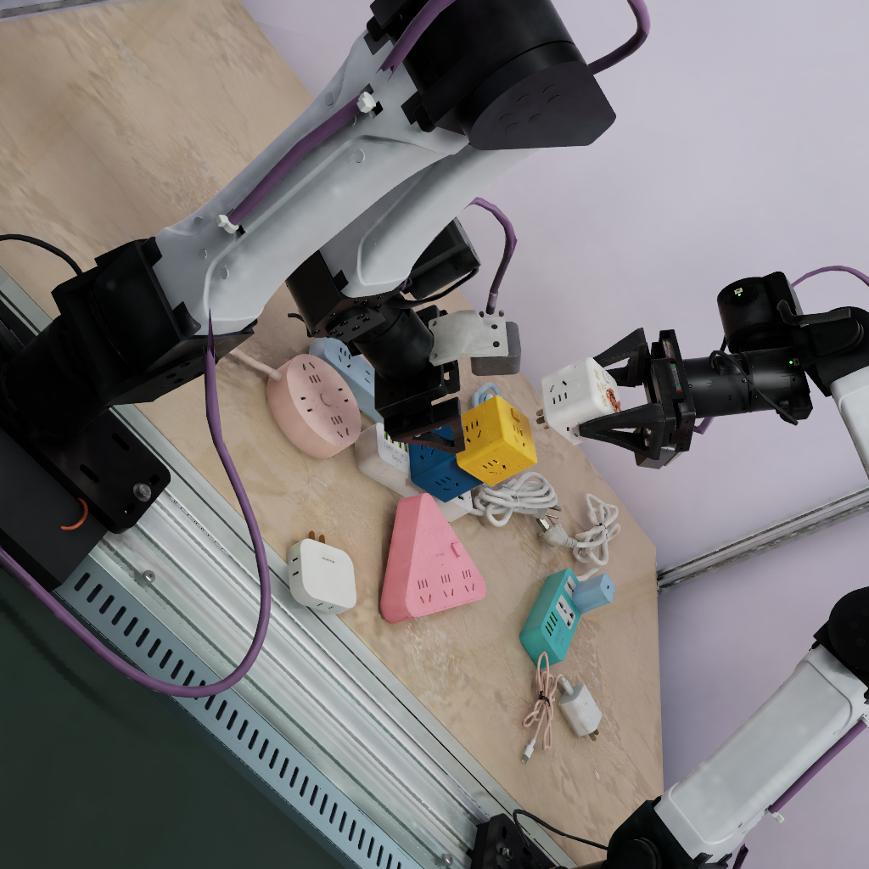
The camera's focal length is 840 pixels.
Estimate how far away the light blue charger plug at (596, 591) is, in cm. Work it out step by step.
Real size ≈ 6.0 cm
Opposite edges: (572, 602), (614, 584)
Size in pixels = sqrt((614 - 572)^2 + (602 - 584)^2) = 46 px
Distance = focal length * real size / size in pixels = 840 * 6.0 / 46 = 109.6 cm
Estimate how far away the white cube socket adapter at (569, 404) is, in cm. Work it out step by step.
Real size ≈ 8.4 cm
Opposite edges: (544, 429), (606, 371)
Size in pixels = sqrt((606 - 544)^2 + (429 - 371)^2) = 85 px
Distance = focal length * real size / size in pixels = 840 * 8.4 / 85 = 83.0 cm
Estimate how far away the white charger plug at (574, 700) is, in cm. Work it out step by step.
Real size ≈ 7.8 cm
Opposite edges: (562, 678), (596, 738)
Size in pixels = sqrt((596 - 562)^2 + (738 - 678)^2) = 69 px
Distance = focal length * real size / size in pixels = 840 * 7.8 / 69 = 95.0 cm
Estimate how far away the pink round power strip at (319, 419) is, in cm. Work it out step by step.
Real size ≈ 9.9 cm
Opposite edges: (288, 360), (337, 452)
Size in pixels = sqrt((337 - 288)^2 + (452 - 360)^2) = 104 px
Distance = focal length * real size / size in pixels = 840 * 9.9 / 104 = 80.0 cm
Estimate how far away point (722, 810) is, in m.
0.670
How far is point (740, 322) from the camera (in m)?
0.797
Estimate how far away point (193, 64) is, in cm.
97.6
